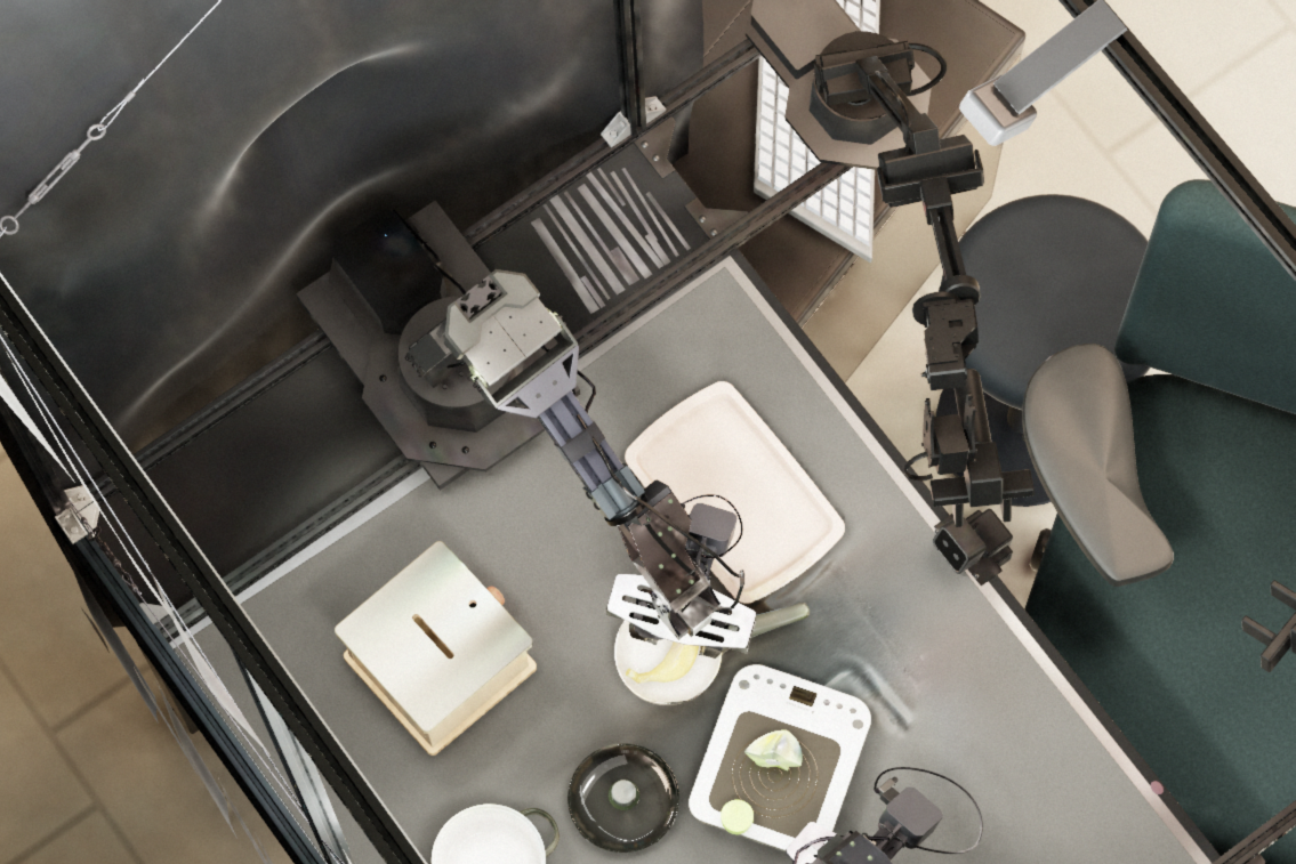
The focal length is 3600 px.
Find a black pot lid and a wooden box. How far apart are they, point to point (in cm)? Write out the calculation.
Black pot lid: at (614, 799), depth ~ 369.5 cm
Wooden box: at (445, 649), depth ~ 376.5 cm
Gap in the image plane ~ 23.2 cm
Depth gap = 376.5 - 369.5 = 7.0 cm
Distance = sqrt(gap in the image plane**2 + depth gap**2) = sqrt(23.2**2 + 7.0**2) = 24.2 cm
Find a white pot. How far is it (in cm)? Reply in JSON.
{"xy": [476, 857], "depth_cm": 371.2}
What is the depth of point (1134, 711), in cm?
396.0
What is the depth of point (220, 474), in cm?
384.8
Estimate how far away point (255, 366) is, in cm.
400.1
